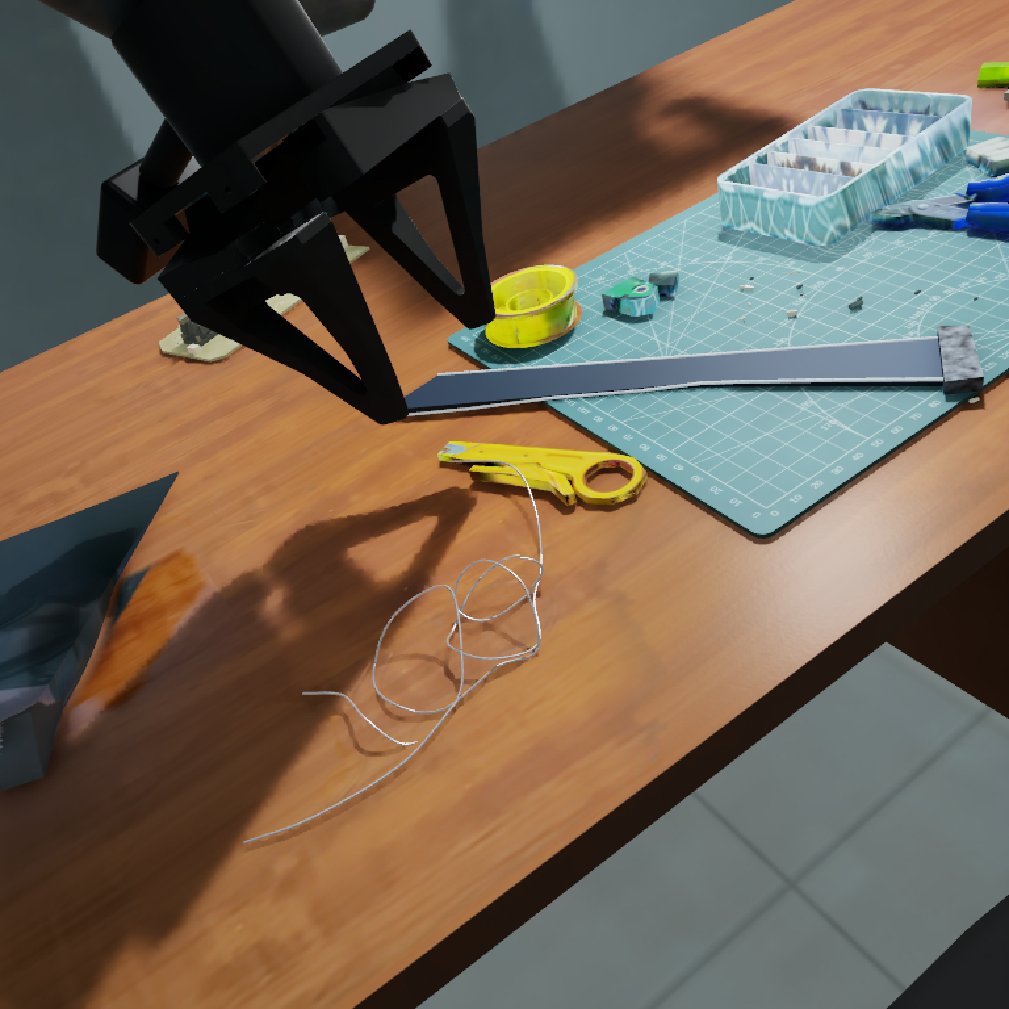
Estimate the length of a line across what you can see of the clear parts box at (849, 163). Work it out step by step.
Physical size: about 13.9 cm
Opposite edges: (741, 231), (959, 94)
Apparent size = sqrt((959 - 741)^2 + (231 - 94)^2) = 257 px
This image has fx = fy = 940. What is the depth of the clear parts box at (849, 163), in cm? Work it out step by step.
Depth = focal length * physical size / apparent size = 940 * 13.9 / 257 = 50.8 cm
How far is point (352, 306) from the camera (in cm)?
29.6
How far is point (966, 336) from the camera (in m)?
0.36
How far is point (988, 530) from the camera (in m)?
0.30
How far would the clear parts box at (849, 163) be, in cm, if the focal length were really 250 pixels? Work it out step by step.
Depth = focal length * physical size / apparent size = 250 * 13.9 / 257 = 13.5 cm
